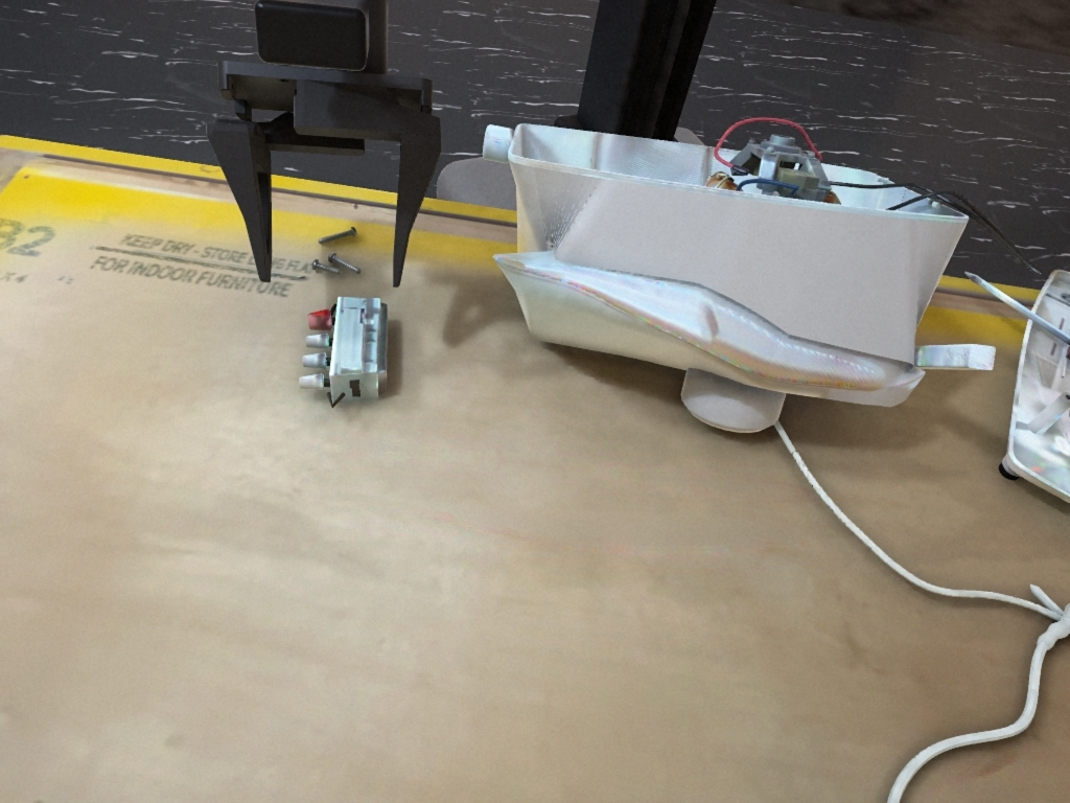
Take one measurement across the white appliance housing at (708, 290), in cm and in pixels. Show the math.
Actual span ~ 21.6 cm
Endpoints: (510, 282), (929, 300)
Span in the image = sqrt((929 - 510)**2 + (300 - 282)**2) = 419 px
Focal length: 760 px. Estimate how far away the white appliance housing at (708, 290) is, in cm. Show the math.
Distance from the camera = focal length * actual span / span in the image = 760 * 21.6 / 419 = 39.2 cm
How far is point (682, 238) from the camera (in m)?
0.371
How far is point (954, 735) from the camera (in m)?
0.365
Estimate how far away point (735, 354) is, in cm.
39.0
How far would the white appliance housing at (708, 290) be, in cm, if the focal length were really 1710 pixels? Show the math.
Distance from the camera = focal length * actual span / span in the image = 1710 * 21.6 / 419 = 88.2 cm
